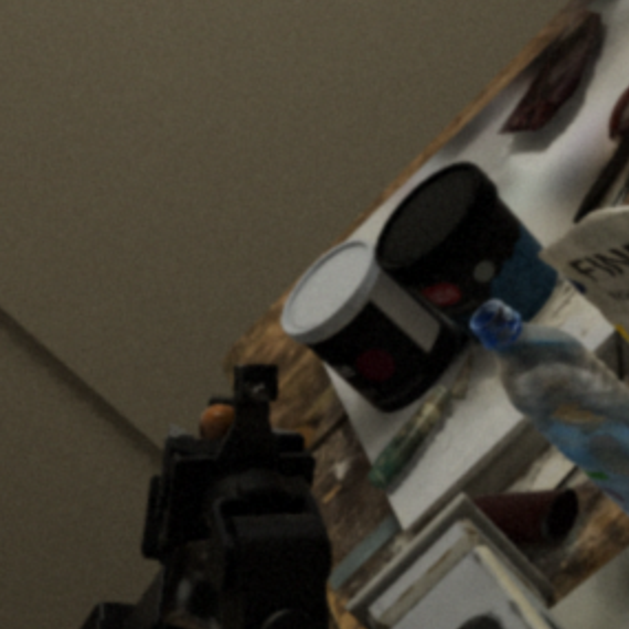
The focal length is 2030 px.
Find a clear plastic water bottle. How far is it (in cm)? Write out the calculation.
Position in the image: (548, 380)
Edge pixels: (553, 443), (617, 378)
Apparent size = sqrt((617 - 553)^2 + (443 - 378)^2) = 91 px
Physical size: about 6.6 cm
Depth = focal length * physical size / apparent size = 2030 * 6.6 / 91 = 147.2 cm
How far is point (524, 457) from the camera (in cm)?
170.8
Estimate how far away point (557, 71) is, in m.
2.03
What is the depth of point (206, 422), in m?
1.49
